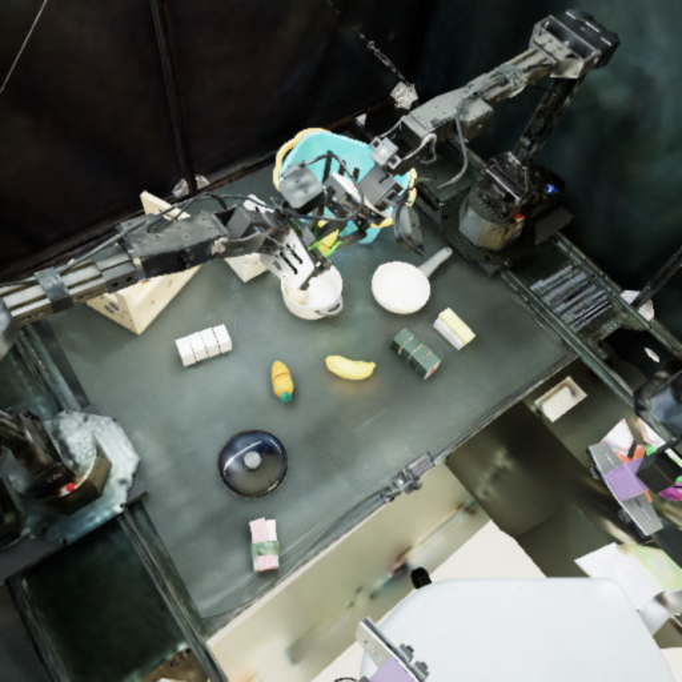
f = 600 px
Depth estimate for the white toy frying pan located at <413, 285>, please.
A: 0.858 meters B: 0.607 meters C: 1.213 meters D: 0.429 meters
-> C
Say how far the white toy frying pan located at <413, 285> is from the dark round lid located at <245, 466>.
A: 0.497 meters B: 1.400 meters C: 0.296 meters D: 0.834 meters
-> A
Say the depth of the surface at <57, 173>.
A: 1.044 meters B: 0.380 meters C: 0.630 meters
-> A
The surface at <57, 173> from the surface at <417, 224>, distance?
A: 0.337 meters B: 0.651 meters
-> B
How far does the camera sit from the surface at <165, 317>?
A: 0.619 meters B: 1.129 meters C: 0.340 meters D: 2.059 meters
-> B
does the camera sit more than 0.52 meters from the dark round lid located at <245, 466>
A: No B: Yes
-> B
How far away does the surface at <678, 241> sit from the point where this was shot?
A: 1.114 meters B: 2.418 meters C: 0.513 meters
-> A
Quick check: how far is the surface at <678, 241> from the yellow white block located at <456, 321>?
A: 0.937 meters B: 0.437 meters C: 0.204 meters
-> B
